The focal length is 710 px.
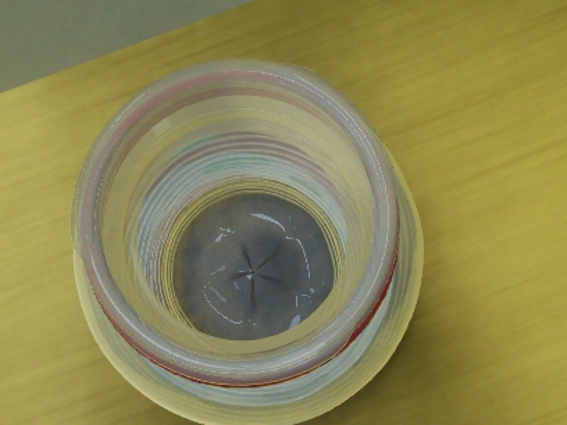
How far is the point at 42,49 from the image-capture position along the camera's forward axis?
0.452ft

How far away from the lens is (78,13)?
12.9 centimetres

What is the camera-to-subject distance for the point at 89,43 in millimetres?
144

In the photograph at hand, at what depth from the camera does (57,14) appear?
0.415 ft

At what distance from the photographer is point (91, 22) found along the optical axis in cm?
13.5

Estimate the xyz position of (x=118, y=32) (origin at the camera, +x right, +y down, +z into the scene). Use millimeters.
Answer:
(-34, -37, 144)

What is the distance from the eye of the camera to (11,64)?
13.9 cm

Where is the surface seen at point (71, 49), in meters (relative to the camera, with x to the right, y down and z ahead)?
(-0.043, -0.033, 0.143)

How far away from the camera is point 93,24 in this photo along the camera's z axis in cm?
13.6

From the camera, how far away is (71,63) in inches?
5.89

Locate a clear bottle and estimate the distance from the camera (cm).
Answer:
[232,207], 28.0 cm
